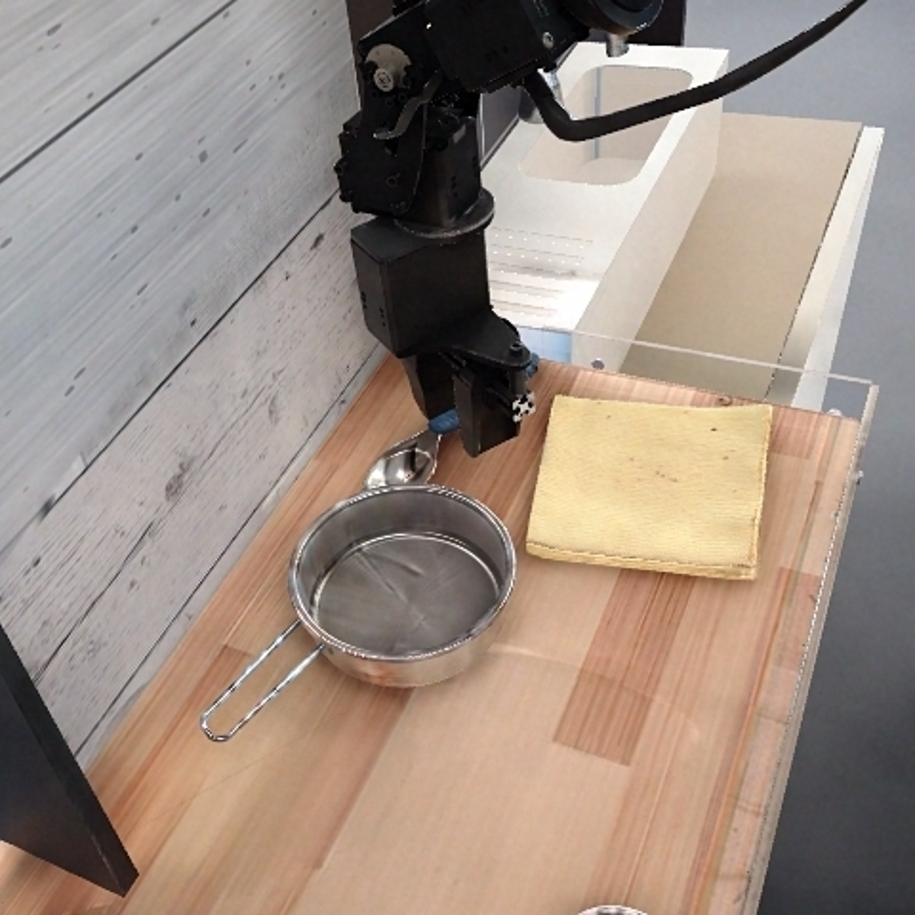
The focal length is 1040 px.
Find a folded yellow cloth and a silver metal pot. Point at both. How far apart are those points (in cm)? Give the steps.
Folded yellow cloth: at (603, 452), depth ≈ 50.2 cm
Silver metal pot: at (387, 624), depth ≈ 45.6 cm
Difference across the image ≈ 13.1 cm
Depth difference = 50.2 - 45.6 = 4.6 cm
Straight-line distance = √(difference across the image² + depth difference²) = √(13.1² + 4.6²) = 13.9 cm
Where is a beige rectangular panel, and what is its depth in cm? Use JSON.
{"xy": [809, 330], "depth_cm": 66.6}
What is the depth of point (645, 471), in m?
0.489
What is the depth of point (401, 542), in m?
0.488
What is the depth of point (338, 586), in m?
0.475
